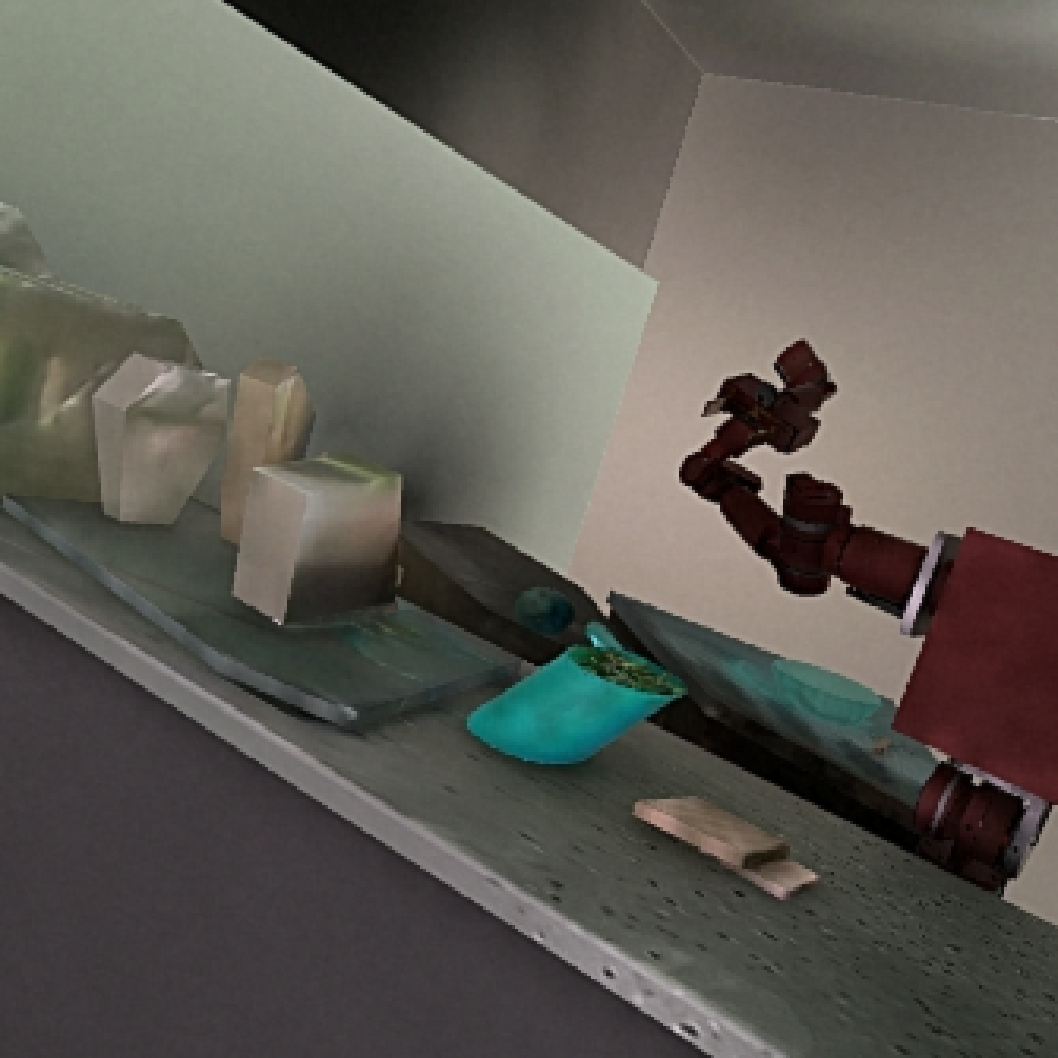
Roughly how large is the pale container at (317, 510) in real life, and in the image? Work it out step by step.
Physical size ≈ 20.3 cm
Edges: (312, 625), (321, 457)
Size in the image = √((321 - 312)² + (625 - 457)²) = 168 px
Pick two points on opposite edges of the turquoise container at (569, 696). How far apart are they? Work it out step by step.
Physical size ≈ 10.6 cm
Edges: (548, 663), (602, 746)
Size in the image = √((602 - 548)² + (746 - 663)²) = 99 px
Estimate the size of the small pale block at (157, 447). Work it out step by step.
Physical size ≈ 23.8 cm
Edges: (153, 523), (162, 360)
Size in the image = √((162 - 153)² + (523 - 360)²) = 163 px
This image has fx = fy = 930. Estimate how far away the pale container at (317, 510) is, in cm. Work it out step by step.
Distance from the camera = focal length × physical size / size in the image = 930 × 20.3 / 168 = 112.4 cm
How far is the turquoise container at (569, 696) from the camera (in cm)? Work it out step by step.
Distance from the camera = focal length × physical size / size in the image = 930 × 10.6 / 99 = 99.6 cm
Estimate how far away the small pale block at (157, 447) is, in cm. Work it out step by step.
Distance from the camera = focal length × physical size / size in the image = 930 × 23.8 / 163 = 135.8 cm
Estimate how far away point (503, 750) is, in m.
0.997
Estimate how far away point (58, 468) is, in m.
1.318
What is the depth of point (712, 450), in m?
1.663
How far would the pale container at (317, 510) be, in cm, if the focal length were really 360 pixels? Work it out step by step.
Distance from the camera = focal length × physical size / size in the image = 360 × 20.3 / 168 = 43.5 cm
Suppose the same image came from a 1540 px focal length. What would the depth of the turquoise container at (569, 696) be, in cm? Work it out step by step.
Distance from the camera = focal length × physical size / size in the image = 1540 × 10.6 / 99 = 164.9 cm
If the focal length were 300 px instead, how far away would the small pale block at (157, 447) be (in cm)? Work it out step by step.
Distance from the camera = focal length × physical size / size in the image = 300 × 23.8 / 163 = 43.8 cm
